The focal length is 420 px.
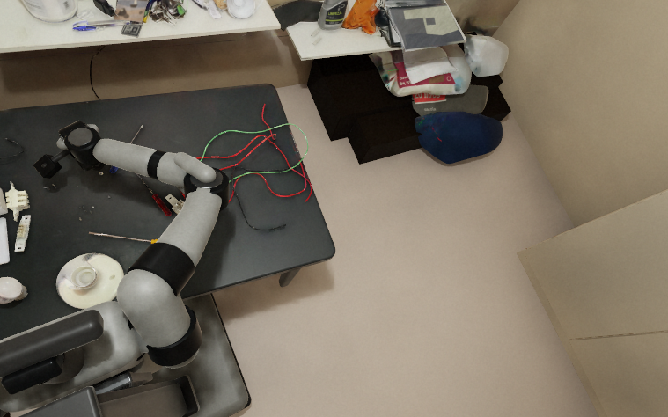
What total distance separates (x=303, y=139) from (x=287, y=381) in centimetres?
117.1

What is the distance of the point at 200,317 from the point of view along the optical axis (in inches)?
63.91

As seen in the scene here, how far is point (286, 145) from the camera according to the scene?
1.36 m

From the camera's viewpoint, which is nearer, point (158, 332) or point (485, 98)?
point (158, 332)

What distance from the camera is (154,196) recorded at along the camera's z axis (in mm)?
1208

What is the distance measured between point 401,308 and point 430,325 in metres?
0.17

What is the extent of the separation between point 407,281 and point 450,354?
40.4 cm

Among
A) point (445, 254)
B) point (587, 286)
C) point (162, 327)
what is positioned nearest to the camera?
point (162, 327)

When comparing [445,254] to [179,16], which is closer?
[179,16]

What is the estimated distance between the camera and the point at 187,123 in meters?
1.32

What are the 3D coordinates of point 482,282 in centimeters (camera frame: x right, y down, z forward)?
(78.9, 39.2, 213.6)

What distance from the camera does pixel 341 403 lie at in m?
1.80

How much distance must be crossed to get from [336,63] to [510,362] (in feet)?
5.73

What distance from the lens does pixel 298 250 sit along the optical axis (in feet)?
4.11

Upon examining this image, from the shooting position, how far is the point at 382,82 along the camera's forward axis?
213.4cm

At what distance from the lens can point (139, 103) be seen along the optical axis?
4.293 feet

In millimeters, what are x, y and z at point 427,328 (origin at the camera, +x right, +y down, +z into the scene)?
(457, 582, 1992)
